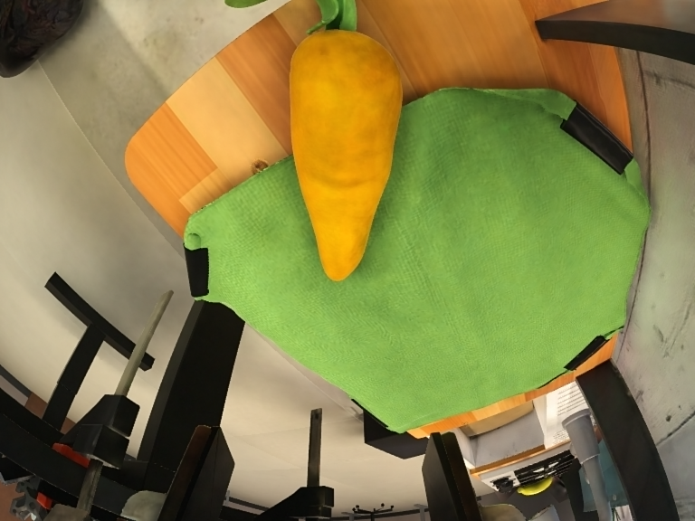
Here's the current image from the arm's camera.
Question: How far from the camera would you say the grey faucet at (594,480) is?
Options: 3.2 cm | 6.5 cm | 26.6 cm | 13.2 cm
Answer: 26.6 cm

Question: Of the orange-yellow carrot at (355,117) and the green towel at (454,235), is the latter farther from the camera?
Options: No | Yes
Answer: Yes

Question: From this vantage point, how far off is the spot at pixel (521,251)?
Options: 8.1 cm | 31.0 cm | 15.8 cm | 4.1 cm
Answer: 15.8 cm

